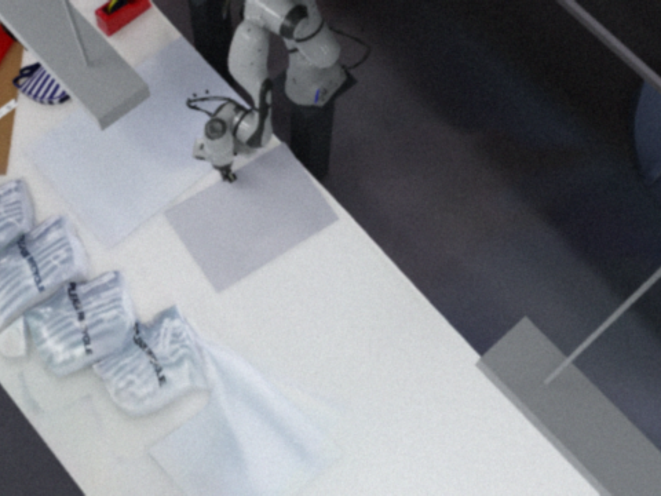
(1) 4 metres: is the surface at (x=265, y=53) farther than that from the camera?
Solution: nope
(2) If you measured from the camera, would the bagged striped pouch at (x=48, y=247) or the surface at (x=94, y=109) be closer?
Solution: In the depth comparison of the bagged striped pouch at (x=48, y=247) and the surface at (x=94, y=109), the closer one is the surface at (x=94, y=109).
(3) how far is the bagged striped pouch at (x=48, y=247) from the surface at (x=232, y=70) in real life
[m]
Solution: The estimated distance from the bagged striped pouch at (x=48, y=247) to the surface at (x=232, y=70) is 0.83 metres.
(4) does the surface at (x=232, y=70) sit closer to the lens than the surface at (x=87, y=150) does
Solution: yep
